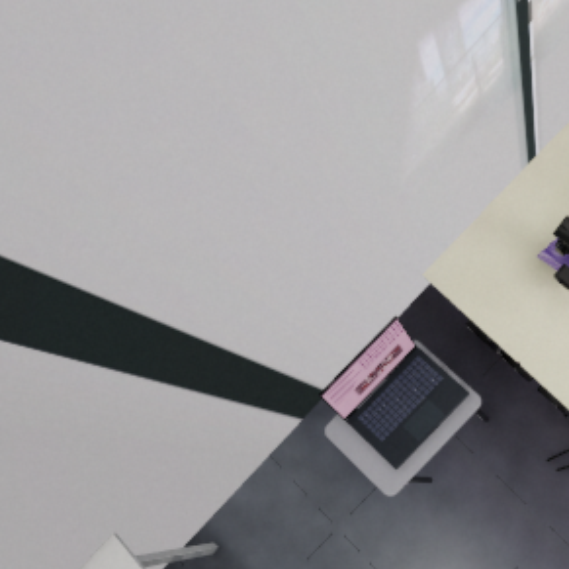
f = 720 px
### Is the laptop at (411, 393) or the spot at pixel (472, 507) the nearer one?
the laptop at (411, 393)

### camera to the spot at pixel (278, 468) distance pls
294 cm

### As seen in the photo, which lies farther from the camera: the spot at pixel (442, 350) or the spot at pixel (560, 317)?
the spot at pixel (442, 350)

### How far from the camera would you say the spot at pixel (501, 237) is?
207 cm

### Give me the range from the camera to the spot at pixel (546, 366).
192 cm

